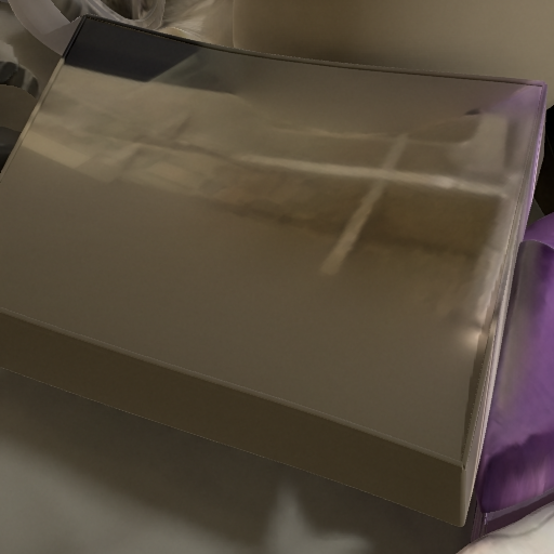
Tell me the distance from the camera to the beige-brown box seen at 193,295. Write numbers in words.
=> Six hundred forty-four millimetres
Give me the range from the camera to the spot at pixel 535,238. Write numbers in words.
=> Six hundred ninety-six millimetres
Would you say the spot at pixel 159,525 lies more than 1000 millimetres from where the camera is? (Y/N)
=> N
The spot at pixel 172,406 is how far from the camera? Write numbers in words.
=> Six hundred forty-one millimetres
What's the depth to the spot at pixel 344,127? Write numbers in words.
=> Six hundred eighty-four millimetres
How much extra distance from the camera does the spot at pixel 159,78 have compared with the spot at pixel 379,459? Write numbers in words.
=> One hundred ten millimetres
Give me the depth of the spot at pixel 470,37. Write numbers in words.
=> Six hundred ninety-eight millimetres
